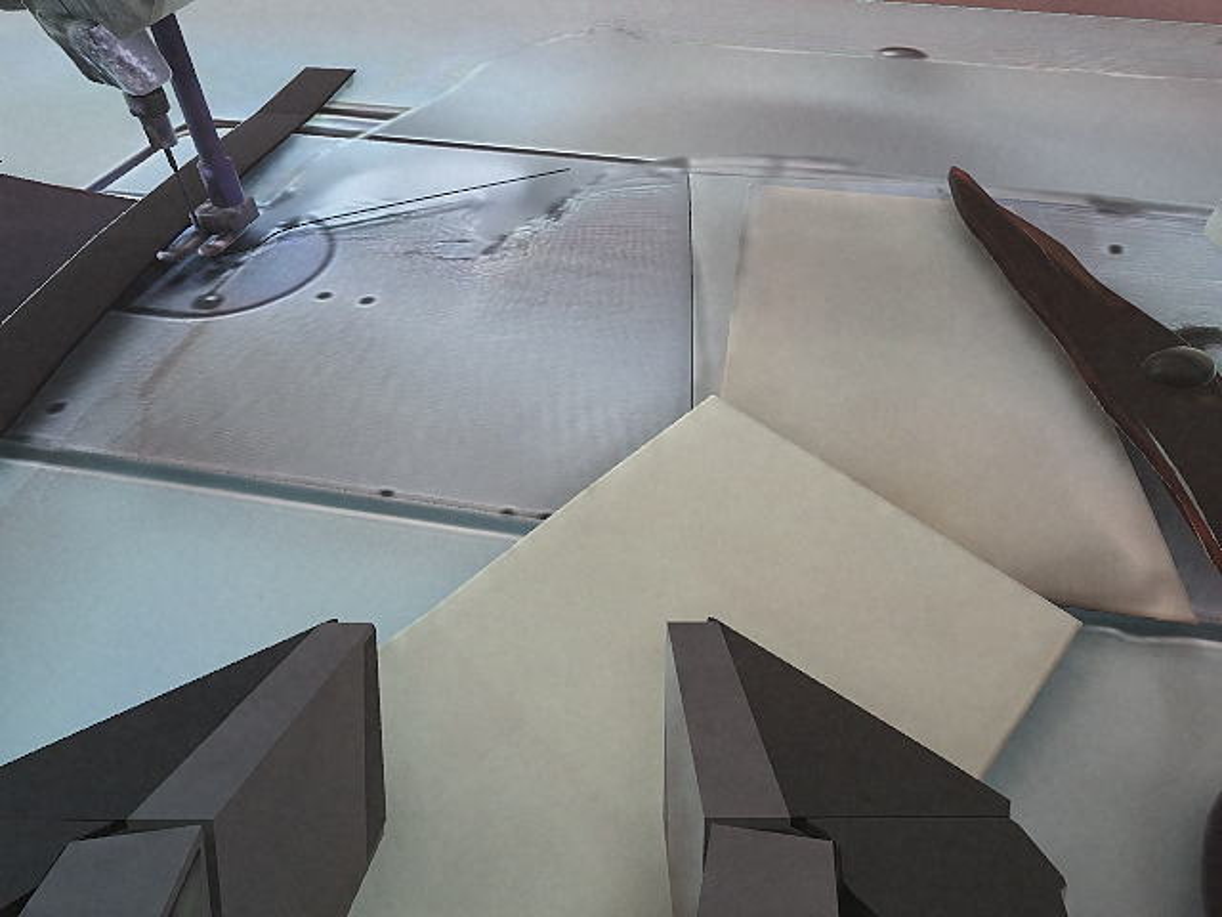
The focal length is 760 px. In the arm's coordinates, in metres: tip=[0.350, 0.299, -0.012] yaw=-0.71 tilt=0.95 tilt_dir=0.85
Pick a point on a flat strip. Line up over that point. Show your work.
Flat strip: pixel (65, 300)
Going straight down, the gripper lands at: (538, 833)
Offset right in the image ≈ -0.137 m
Offset up in the image ≈ 0.134 m
Image right, in the arm's axes = (cos(yaw), sin(yaw)) = (cos(-0.71), sin(-0.71)) = (0.758, -0.652)
Image up, in the arm's axes = (-sin(yaw), cos(yaw)) = (0.652, 0.758)
Move = offset right × image right + offset up × image up = -0.137 × (0.758, -0.652) + 0.134 × (0.652, 0.758) = (-0.016, 0.191) m
Target = tip + move = (0.350, 0.299) + (-0.016, 0.191) = (0.334, 0.490) m
Distance to move = √((-0.016)² + 0.191²) = 0.192 m
Lined up before the move (within 0.02 m)? 0.192 ≥ 0.02, so no
